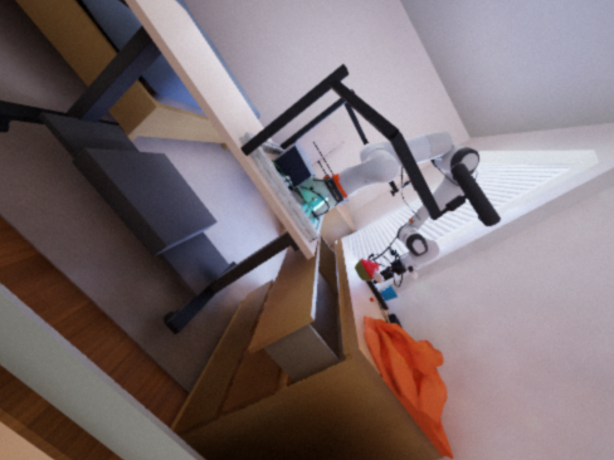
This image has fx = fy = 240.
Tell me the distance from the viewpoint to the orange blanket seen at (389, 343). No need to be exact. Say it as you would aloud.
Seventy centimetres

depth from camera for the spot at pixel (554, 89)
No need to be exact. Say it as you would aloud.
One hundred seventy centimetres

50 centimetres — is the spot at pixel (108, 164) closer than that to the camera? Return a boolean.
False

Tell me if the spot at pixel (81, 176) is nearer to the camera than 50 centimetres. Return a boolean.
False

